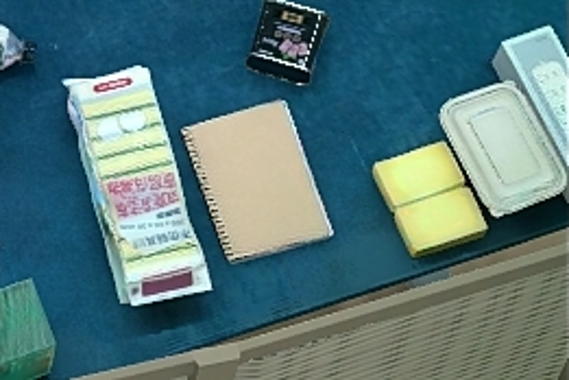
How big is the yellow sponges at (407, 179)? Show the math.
True span ≈ 11.4 cm
Edges: (379, 191), (455, 160)
Apparent span = √((455 − 379)² + (191 − 160)²) = 82 px
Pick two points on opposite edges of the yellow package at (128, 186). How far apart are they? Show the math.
True span ≈ 12.0 cm
Edges: (91, 196), (178, 173)
Apparent span = √((178 − 91)² + (196 − 173)²) = 90 px
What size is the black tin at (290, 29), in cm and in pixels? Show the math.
True span ≈ 10.6 cm
Edges: (277, 78), (298, 4)
Apparent span = √((298 − 277)² + (78 − 4)²) = 77 px
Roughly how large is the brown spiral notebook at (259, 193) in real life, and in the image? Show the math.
True span ≈ 21.0 cm
Edges: (231, 113), (280, 251)
Apparent span = √((280 − 231)² + (251 − 113)²) = 146 px
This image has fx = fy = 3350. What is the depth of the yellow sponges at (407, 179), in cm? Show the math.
Distance = focal length × true span ÷ apparent span = 3350 × 11.4 ÷ 82 = 465.7 cm
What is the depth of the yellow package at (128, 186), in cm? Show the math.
Distance = focal length × true span ÷ apparent span = 3350 × 12.0 ÷ 90 = 446.7 cm
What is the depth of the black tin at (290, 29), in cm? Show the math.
Distance = focal length × true span ÷ apparent span = 3350 × 10.6 ÷ 77 = 461.2 cm
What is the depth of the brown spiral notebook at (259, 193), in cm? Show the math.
Distance = focal length × true span ÷ apparent span = 3350 × 21.0 ÷ 146 = 481.8 cm
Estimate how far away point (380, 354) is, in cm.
350.1
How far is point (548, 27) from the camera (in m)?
4.625
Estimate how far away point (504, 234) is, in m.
4.528
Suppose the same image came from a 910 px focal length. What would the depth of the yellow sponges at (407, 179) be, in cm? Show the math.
Distance = focal length × true span ÷ apparent span = 910 × 11.4 ÷ 82 = 126.5 cm
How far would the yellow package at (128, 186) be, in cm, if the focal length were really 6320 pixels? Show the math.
Distance = focal length × true span ÷ apparent span = 6320 × 12.0 ÷ 90 = 842.7 cm
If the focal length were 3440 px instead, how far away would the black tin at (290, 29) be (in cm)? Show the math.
Distance = focal length × true span ÷ apparent span = 3440 × 10.6 ÷ 77 = 473.6 cm
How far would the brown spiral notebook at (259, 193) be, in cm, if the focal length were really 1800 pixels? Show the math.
Distance = focal length × true span ÷ apparent span = 1800 × 21.0 ÷ 146 = 258.9 cm
